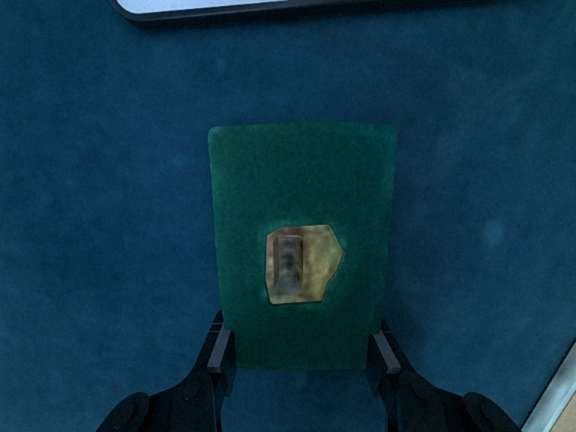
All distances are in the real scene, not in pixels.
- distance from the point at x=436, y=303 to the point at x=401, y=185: 0.086 metres
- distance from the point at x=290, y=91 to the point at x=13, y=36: 0.150 metres
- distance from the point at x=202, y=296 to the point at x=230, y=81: 0.134 metres
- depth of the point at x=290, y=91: 0.094 metres
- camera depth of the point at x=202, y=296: 0.115 metres
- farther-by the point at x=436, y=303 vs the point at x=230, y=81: 0.022 metres
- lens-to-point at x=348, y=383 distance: 0.127 metres
